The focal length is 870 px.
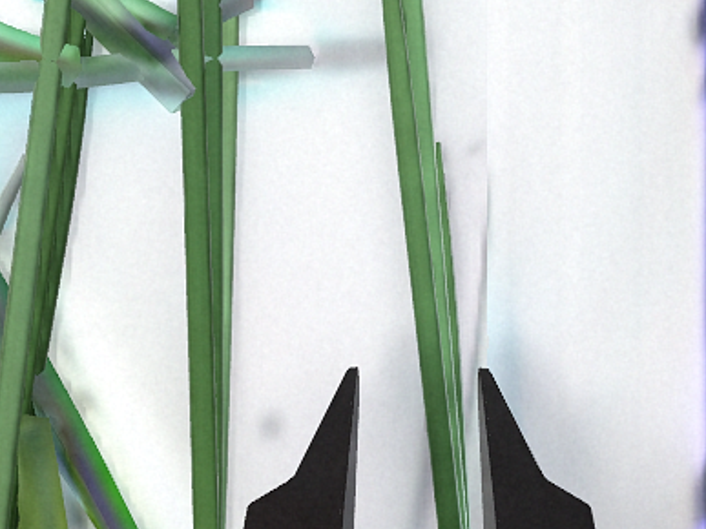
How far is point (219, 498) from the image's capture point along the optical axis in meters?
0.15

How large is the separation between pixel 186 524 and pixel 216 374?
0.091 ft

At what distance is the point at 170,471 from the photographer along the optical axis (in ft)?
0.51

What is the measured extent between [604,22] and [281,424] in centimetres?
9.1

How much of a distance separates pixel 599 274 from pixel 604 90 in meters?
0.03

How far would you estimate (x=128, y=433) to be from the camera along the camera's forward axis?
0.16 meters

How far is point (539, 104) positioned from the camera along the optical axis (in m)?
0.15

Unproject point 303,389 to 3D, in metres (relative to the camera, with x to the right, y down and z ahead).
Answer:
(-0.009, 0.023, 0.160)

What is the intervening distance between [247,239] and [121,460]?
45mm

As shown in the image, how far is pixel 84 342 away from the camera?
15.5cm

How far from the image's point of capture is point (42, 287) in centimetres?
15.1

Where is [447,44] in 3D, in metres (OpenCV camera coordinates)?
(0.018, -0.042, 0.165)

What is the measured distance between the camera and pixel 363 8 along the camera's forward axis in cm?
16.3

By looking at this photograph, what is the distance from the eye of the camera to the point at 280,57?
0.16m

